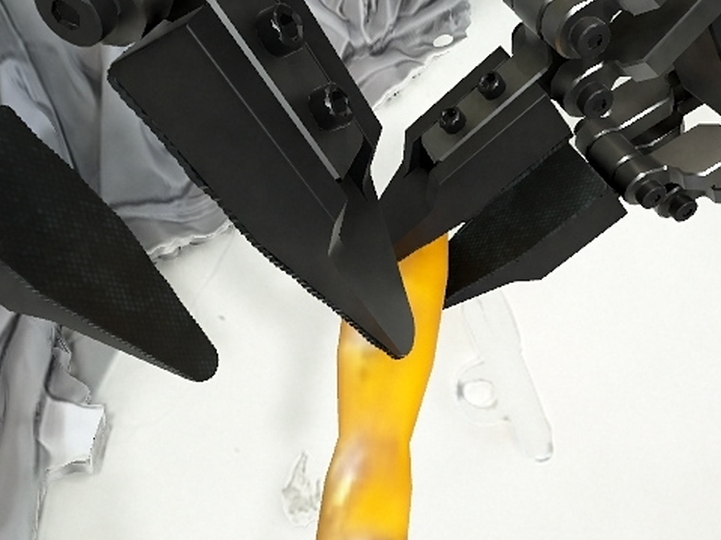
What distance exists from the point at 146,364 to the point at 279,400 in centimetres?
7.9

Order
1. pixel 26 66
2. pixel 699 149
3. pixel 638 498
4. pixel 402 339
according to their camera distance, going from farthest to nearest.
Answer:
pixel 638 498, pixel 26 66, pixel 699 149, pixel 402 339

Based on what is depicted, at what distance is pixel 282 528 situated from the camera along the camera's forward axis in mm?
355

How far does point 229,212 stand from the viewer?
3.00 inches

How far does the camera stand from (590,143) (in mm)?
142

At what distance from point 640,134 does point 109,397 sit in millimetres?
321

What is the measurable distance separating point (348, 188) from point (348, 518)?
66 mm

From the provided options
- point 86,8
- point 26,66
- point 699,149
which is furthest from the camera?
point 26,66

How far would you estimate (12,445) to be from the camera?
0.333 m

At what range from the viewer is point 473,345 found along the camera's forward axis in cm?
39.0

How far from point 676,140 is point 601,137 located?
0.054 feet

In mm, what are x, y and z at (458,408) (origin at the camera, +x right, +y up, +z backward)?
(62, -85, -379)

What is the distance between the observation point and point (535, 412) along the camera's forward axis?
381 mm

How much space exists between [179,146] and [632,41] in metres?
0.078

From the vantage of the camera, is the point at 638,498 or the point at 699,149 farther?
the point at 638,498

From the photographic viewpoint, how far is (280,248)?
0.079 m

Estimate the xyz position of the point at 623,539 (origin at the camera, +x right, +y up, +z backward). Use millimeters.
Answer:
(161, -164, -365)

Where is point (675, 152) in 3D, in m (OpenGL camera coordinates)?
(0.070, 0.026, -0.130)

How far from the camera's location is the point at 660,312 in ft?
1.326

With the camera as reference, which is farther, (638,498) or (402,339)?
(638,498)

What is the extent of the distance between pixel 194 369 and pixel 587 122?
10.5 cm

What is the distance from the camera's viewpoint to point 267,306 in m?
0.388
